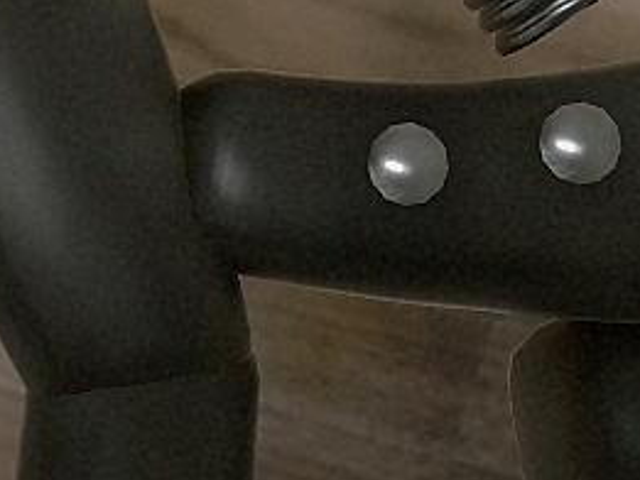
measured depth of the black grip trainer near (13, 175) ... 6.2 cm
camera depth of point (312, 116) ... 6.6 cm
depth to point (261, 415) ... 18.2 cm
deeper object, point (562, 270) vs point (378, 69) ... point (378, 69)
camera depth of point (320, 108) ... 6.6 cm
the black grip trainer near (13, 175) → point (320, 108) length ... 2.2 cm
